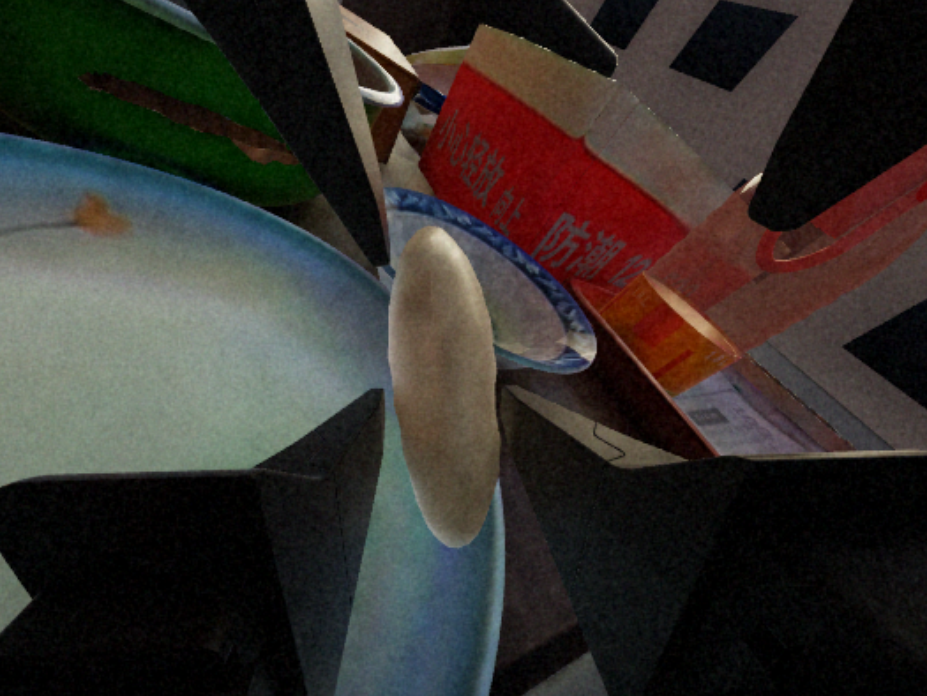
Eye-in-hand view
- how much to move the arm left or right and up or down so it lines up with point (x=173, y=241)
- Left by 0.126 m / up by 0.045 m
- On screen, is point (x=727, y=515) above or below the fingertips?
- Below
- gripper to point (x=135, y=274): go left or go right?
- Left
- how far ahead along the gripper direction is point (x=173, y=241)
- 0.086 m
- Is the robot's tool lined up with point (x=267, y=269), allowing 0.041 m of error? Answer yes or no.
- No
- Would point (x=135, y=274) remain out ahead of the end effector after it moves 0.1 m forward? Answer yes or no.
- No
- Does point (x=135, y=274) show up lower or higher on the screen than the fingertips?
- Higher
